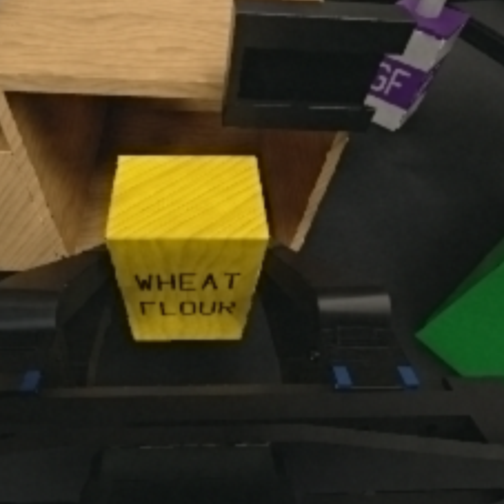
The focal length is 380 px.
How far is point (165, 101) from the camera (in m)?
0.32
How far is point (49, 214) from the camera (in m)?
0.19
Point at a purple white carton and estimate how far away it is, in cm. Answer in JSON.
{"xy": [447, 25], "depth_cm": 28.2}
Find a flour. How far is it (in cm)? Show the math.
Position in the image: (189, 236)
Opposite edges: (109, 247), (265, 247)
Span in pixels = 265 - 109 = 156 px
Physical span ≈ 4.9 cm
Distance = focal length · physical span / span in pixels = 380 · 4.9 / 156 = 11.9 cm
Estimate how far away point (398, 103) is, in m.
0.32
